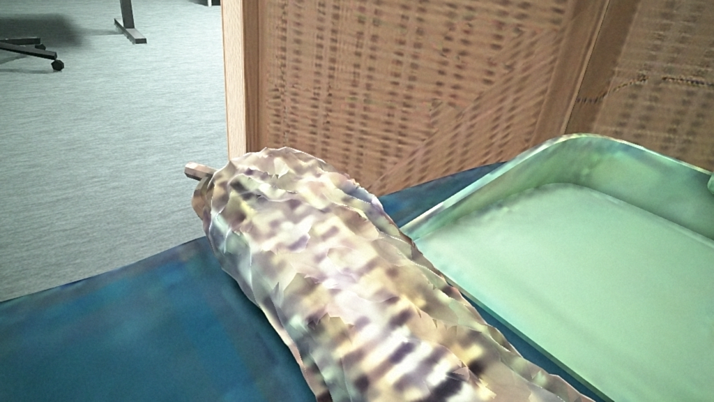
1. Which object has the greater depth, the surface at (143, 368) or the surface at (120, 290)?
surface at (120, 290)
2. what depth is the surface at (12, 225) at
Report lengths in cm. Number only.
136.2
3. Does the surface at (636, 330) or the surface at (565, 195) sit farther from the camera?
surface at (565, 195)
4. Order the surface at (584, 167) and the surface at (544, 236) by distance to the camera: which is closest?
surface at (544, 236)
